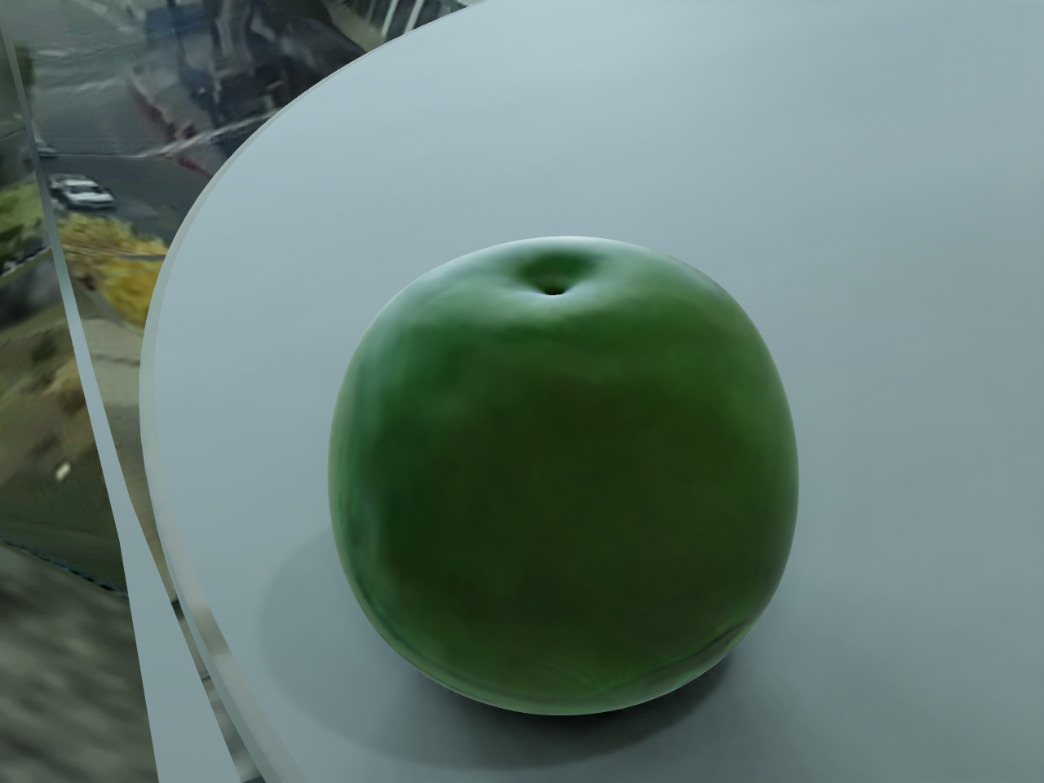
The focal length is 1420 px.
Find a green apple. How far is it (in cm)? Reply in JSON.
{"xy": [563, 442], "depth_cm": 20.4}
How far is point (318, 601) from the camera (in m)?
0.274
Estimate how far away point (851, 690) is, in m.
0.244
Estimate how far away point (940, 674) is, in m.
0.246
